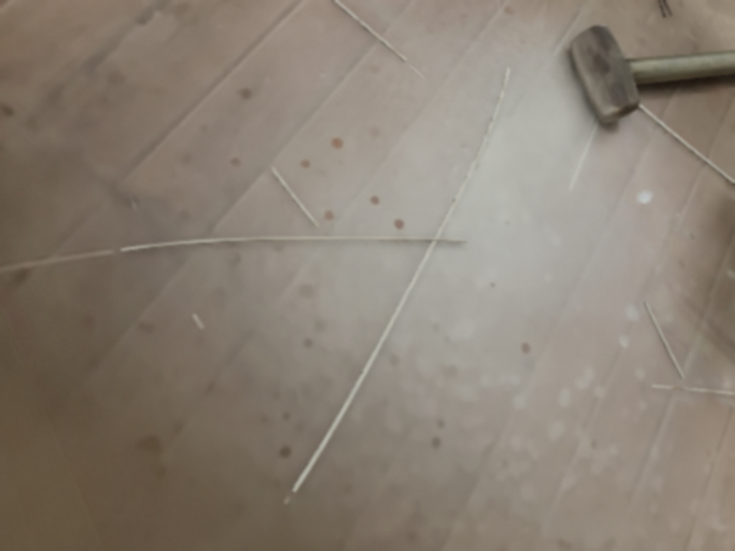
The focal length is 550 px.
Which has the lower depth value, pixel (x=335, y=25) or pixel (x=623, y=175)? -> pixel (x=335, y=25)
What is the depth value of the sledgehammer located at (x=607, y=92) (centimetres)? No need to be exact. Digits only. -> 58
Which of pixel (x=217, y=413) and pixel (x=422, y=233) is at the front, depth-wise? -> pixel (x=217, y=413)
What distance separates pixel (x=55, y=419) from the camera (centimetres)? No need to be exact. Digits only. -> 38
Distance of pixel (x=438, y=154) from the lens (centimetres)? No need to be exact. Digits only. -> 53
In this picture, how far from the camera is pixel (x=302, y=444) (centimetres)? No need to be exact. Digits only. -> 43
Between the sledgehammer located at (x=607, y=92) and pixel (x=55, y=419), how far is it (centimetres)? No need to be exact. Digits only. -> 59
